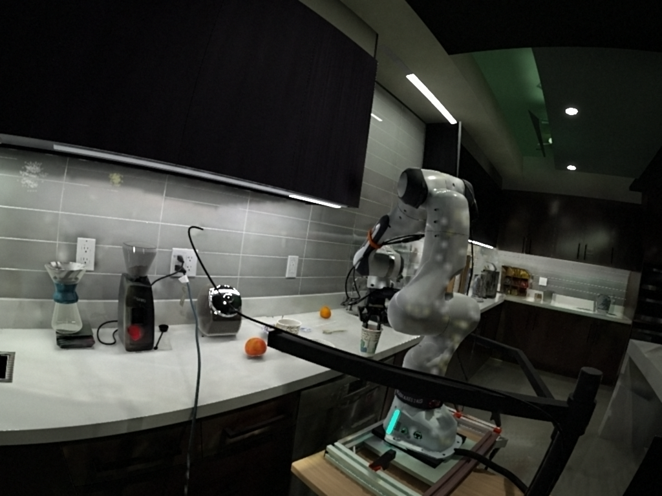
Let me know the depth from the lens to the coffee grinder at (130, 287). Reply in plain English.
Roughly 848 millimetres.
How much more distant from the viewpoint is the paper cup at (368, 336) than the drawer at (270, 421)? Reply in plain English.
378 millimetres, approximately.
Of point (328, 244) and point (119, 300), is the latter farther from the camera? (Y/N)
N
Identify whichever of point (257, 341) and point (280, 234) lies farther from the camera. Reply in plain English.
That's point (280, 234).
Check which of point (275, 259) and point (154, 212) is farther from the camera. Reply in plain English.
That's point (275, 259).
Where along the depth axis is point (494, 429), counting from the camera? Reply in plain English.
Looks like 755 millimetres.
